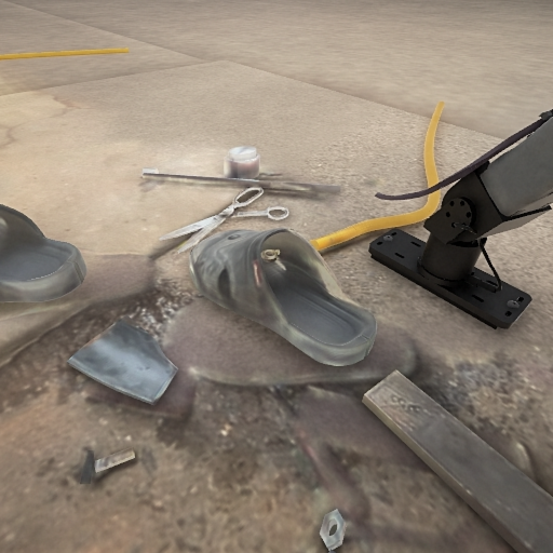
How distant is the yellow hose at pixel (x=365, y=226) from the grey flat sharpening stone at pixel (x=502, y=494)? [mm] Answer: 369
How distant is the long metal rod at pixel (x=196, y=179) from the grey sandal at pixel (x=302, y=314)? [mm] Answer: 406
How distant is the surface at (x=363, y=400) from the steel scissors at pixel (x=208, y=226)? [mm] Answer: 351
